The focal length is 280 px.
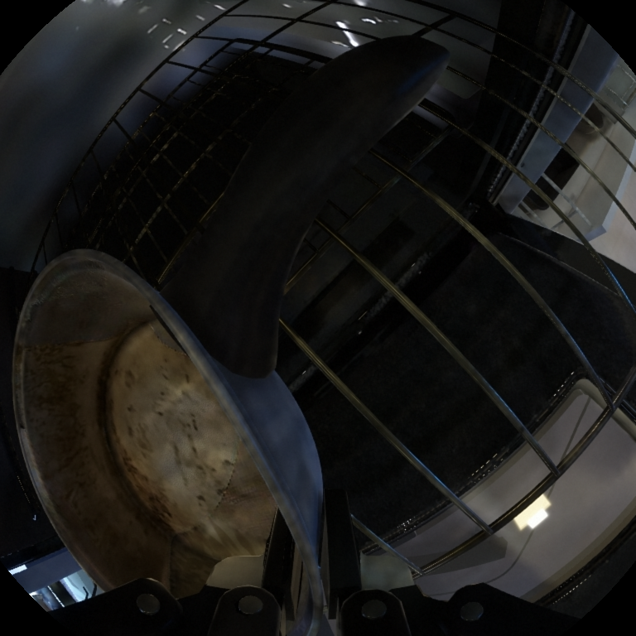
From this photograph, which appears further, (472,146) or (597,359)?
(472,146)

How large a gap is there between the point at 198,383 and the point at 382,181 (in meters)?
0.361

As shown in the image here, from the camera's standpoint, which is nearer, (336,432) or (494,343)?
(494,343)

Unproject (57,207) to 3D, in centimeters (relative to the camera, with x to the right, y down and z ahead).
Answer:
(-28.2, -12.0, 18.6)

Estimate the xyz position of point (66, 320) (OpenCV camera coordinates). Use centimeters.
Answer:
(-11.2, 0.1, 8.7)

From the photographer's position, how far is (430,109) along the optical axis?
0.303 ft

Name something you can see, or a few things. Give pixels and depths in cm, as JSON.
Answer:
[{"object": "oven rack", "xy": [550, 479], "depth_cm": 7.2}, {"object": "pan", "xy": [150, 448], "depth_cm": 11.6}]

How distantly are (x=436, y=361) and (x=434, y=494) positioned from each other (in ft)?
0.429

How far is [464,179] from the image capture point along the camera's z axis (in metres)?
0.293

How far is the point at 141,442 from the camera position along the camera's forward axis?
0.388 feet

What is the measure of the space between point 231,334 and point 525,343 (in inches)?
10.01

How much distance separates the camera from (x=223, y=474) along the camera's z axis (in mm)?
104

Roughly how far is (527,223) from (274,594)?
17.79 inches

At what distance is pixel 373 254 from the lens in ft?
1.179

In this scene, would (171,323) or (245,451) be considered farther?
(245,451)

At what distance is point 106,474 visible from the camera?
0.113 m

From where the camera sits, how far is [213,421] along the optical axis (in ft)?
0.347

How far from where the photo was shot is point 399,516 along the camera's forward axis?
19.4 centimetres
